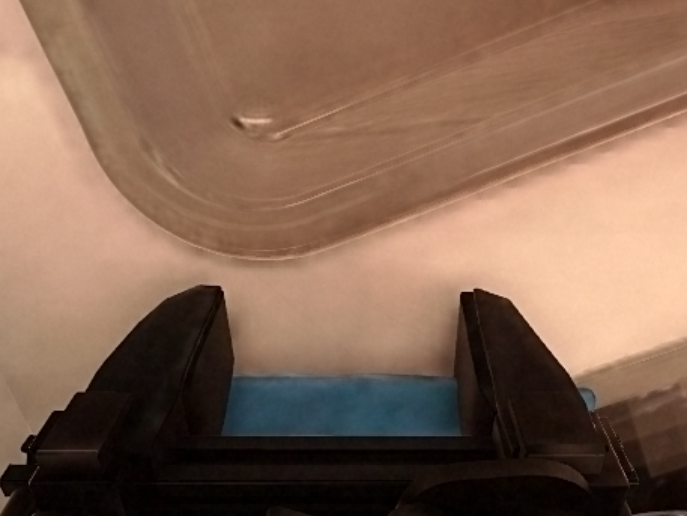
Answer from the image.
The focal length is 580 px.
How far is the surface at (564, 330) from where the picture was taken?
13.5 centimeters

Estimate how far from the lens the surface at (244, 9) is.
19.3 centimeters

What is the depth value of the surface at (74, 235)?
14.2 centimeters

